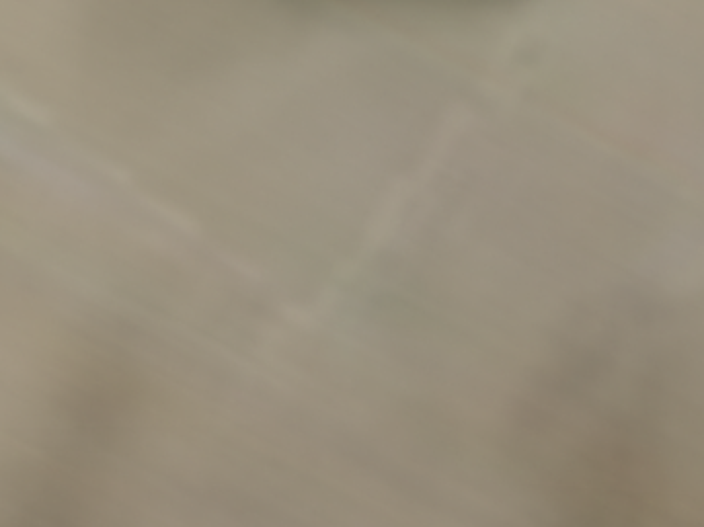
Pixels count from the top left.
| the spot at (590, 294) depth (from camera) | 21.0 centimetres. |
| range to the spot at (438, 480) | 21.2 centimetres. |
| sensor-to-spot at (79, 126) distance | 21.5 centimetres. |
